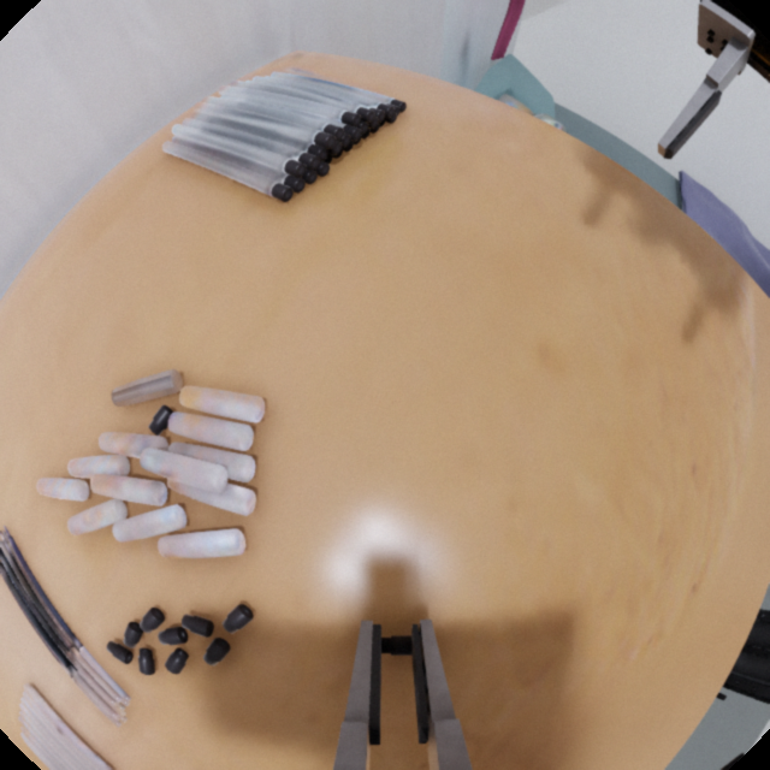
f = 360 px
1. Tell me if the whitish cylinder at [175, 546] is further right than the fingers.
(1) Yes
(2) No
(2)
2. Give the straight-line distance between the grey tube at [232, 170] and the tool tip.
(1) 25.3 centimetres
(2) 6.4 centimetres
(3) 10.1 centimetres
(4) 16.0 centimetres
(1)
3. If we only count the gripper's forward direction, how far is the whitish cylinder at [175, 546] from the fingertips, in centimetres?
1.0 centimetres
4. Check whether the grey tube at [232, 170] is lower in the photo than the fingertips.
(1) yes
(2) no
(2)
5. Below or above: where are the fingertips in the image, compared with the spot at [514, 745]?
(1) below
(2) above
(2)
